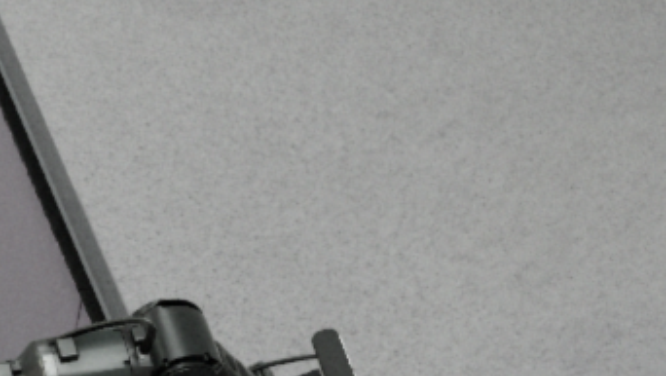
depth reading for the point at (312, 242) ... 2.64m.
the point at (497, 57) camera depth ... 2.85m.
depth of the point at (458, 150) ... 2.75m.
